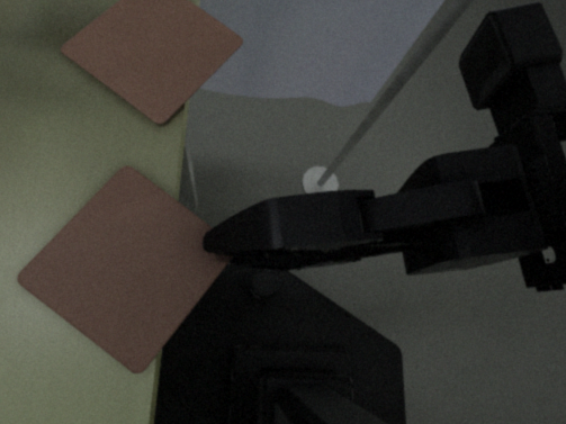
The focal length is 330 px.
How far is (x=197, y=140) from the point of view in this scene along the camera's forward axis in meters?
1.046

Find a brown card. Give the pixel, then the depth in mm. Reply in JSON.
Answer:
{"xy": [155, 267], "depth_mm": 201}

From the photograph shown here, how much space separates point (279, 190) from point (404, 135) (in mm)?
502

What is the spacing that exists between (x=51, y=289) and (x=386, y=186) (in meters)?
1.066

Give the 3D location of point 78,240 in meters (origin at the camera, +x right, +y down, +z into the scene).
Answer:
(-0.129, 0.018, 0.197)

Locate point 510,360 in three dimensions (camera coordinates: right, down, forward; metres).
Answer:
(0.689, 0.456, 1.025)

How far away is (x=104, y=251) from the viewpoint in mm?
198

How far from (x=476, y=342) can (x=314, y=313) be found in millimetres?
669

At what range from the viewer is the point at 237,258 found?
224mm

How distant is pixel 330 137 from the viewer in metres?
1.144

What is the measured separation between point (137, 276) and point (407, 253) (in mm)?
173

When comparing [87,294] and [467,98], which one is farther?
[467,98]

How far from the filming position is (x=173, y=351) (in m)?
0.581

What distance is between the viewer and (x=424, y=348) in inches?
38.71

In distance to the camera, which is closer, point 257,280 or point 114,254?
point 114,254

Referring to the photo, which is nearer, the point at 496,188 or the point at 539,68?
the point at 496,188

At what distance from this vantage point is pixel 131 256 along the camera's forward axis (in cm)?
20.0

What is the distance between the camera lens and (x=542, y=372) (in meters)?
1.033
